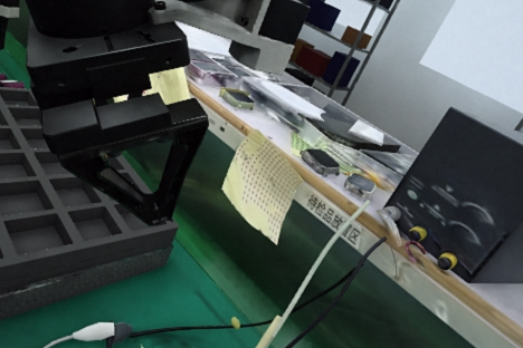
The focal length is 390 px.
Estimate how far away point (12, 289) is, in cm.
42.1
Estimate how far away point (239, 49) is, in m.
0.23
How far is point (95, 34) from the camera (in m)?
0.17
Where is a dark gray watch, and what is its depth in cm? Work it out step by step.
Pixel: (323, 167)
Edge pixels: (306, 149), (333, 173)
Size in pixels = √((333 - 306)² + (173 - 149)²) = 36 px
Actual size ≈ 4.8 cm
Depth = focal length × actual size / size in pixels = 390 × 4.8 / 36 = 52.0 cm
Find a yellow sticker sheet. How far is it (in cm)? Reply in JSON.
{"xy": [255, 175], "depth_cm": 54.4}
